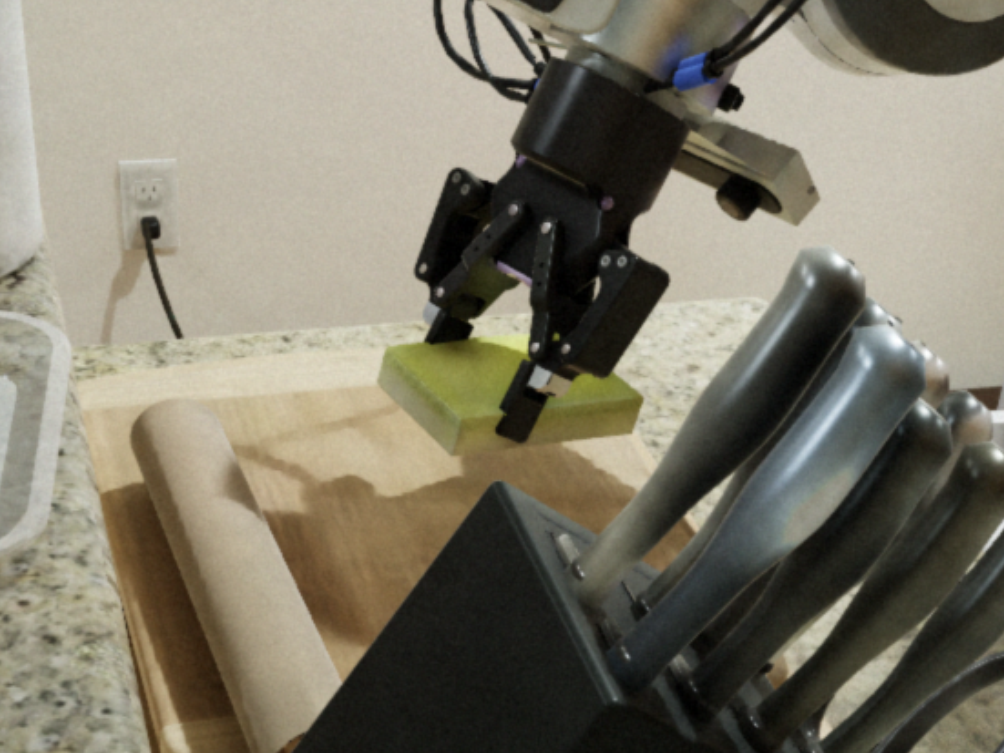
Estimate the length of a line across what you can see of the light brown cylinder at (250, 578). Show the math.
True size ~ 4.4 cm
Edge pixels: (193, 601), (286, 565)
Apparent size = sqrt((286 - 193)**2 + (601 - 565)**2) = 100 px
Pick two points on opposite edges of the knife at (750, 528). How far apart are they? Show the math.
True size ~ 12.5 cm
Edge pixels: (621, 678), (910, 344)
Apparent size = sqrt((910 - 621)**2 + (678 - 344)**2) = 442 px
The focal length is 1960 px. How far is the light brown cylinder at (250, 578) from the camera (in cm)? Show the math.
Depth = focal length * true size / apparent size = 1960 * 4.4 / 100 = 86.2 cm
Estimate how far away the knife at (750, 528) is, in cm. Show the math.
Depth = focal length * true size / apparent size = 1960 * 12.5 / 442 = 55.4 cm
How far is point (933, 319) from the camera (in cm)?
277.7
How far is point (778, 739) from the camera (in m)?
0.597
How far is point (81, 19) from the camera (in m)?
2.224
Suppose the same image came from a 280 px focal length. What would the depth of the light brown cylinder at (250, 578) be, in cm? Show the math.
Depth = focal length * true size / apparent size = 280 * 4.4 / 100 = 12.3 cm
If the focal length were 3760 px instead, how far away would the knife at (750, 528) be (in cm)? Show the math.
Depth = focal length * true size / apparent size = 3760 * 12.5 / 442 = 106.3 cm
